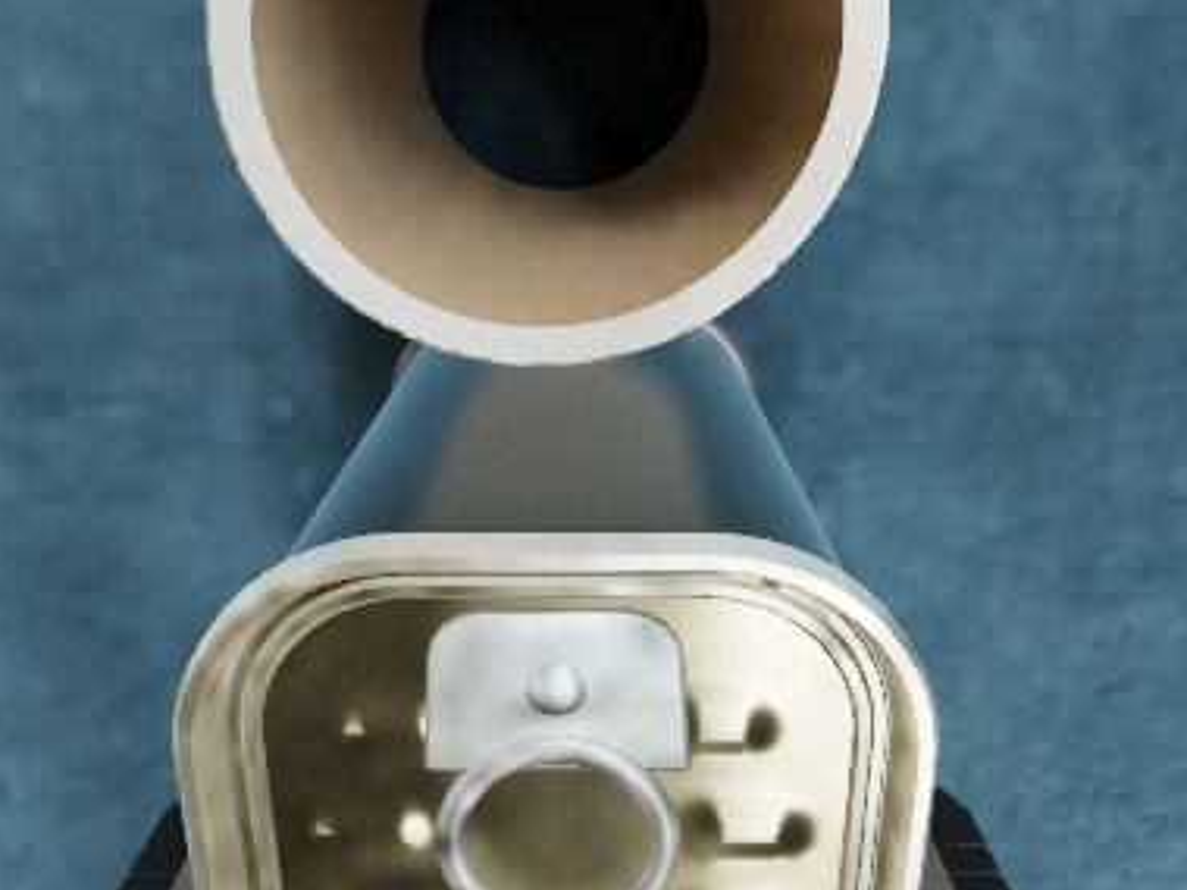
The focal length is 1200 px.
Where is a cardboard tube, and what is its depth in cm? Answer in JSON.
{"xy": [778, 151], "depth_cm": 9.8}
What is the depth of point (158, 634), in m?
0.206
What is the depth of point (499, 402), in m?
0.119
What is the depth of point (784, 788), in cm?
9.0
